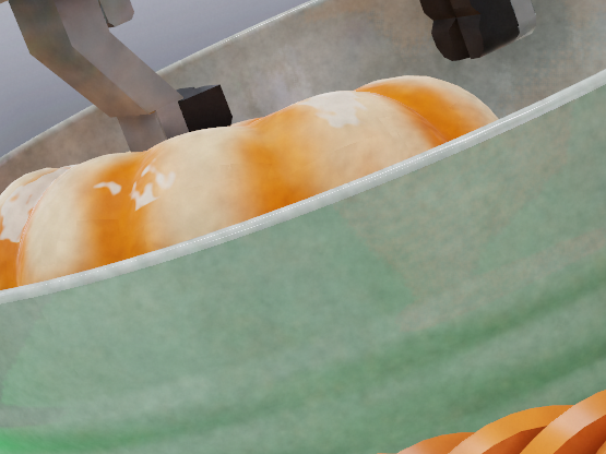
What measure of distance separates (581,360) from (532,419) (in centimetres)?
9.7

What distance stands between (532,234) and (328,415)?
3.9cm

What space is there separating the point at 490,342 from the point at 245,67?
0.632 feet

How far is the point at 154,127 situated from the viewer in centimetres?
34.2

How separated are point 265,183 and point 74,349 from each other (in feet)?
0.174

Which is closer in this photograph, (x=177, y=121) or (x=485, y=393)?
(x=485, y=393)

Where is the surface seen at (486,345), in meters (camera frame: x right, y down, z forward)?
(0.026, 0.016, 0.257)

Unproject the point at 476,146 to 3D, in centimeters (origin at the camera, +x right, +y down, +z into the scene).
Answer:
(2.3, -1.1, 24.7)

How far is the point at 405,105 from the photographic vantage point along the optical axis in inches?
13.05

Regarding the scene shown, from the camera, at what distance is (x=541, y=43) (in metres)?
0.430

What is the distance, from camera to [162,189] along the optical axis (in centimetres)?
30.9

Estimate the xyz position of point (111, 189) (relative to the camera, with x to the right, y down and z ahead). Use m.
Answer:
(-0.033, -0.006, 0.317)

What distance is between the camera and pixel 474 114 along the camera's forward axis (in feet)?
1.106

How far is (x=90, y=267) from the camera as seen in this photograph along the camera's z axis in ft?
1.022

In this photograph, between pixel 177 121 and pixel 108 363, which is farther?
pixel 177 121

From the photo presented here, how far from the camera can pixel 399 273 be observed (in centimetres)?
25.2

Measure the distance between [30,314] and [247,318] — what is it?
0.115 feet

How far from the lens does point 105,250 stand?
0.311m

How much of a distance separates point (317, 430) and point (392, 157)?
2.57 inches

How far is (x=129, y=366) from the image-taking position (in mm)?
267
